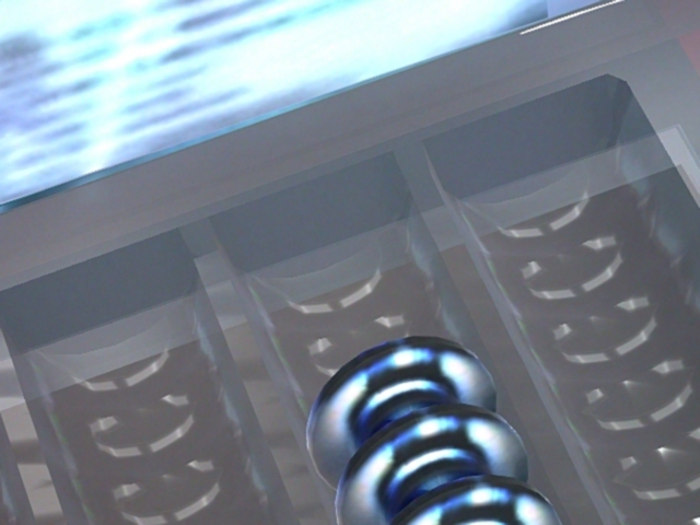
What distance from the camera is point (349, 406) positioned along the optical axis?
0.48 metres

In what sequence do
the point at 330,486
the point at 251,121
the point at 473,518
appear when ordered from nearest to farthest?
the point at 473,518
the point at 330,486
the point at 251,121

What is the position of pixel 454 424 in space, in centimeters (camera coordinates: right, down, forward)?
(2.1, 3.2, 46.8)

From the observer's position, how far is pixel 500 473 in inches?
18.80

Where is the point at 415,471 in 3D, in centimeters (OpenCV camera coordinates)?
(1.3, 4.1, 46.7)

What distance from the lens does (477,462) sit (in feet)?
1.55

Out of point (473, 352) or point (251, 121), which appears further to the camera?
point (251, 121)

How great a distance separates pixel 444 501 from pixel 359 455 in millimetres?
22

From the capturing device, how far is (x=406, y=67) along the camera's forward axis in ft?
2.03

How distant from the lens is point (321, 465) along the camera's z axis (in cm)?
48.6

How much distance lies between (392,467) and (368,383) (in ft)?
0.06

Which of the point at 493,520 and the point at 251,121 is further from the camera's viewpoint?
the point at 251,121

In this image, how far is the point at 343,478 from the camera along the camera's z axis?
0.47 meters

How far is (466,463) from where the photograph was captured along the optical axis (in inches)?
18.44

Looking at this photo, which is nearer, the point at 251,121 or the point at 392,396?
the point at 392,396

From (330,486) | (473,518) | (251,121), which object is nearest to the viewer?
(473,518)

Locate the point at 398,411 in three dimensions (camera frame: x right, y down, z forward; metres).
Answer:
(0.010, 0.030, 0.476)

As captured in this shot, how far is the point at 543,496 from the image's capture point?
46.6 cm

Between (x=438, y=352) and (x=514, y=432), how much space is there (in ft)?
0.07

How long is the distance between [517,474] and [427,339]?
0.03 m

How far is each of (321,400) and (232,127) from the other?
151 mm

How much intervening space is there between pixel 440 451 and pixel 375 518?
19mm

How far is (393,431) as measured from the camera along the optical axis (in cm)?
46.5
